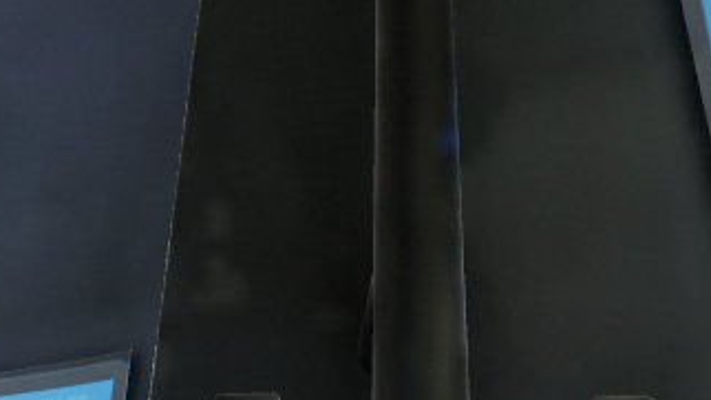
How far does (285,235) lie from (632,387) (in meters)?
0.061

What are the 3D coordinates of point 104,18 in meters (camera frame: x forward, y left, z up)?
(0.562, 0.122, 0.088)

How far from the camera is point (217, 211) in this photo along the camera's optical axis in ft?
0.622

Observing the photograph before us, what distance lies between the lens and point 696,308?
0.602 ft

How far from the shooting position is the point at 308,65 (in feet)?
0.689

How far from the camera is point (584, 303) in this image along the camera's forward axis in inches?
7.20

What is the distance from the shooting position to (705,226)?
0.194m

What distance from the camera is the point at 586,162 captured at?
7.89 inches

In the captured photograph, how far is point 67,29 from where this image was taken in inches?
22.39

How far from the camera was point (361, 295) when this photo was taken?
0.181m

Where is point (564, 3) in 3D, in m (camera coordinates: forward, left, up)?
(0.224, -0.041, 0.038)

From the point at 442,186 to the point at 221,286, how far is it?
0.154 ft

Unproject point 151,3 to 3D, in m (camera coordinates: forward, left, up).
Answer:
(0.556, 0.098, 0.094)

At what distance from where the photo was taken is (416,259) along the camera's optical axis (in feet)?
0.470
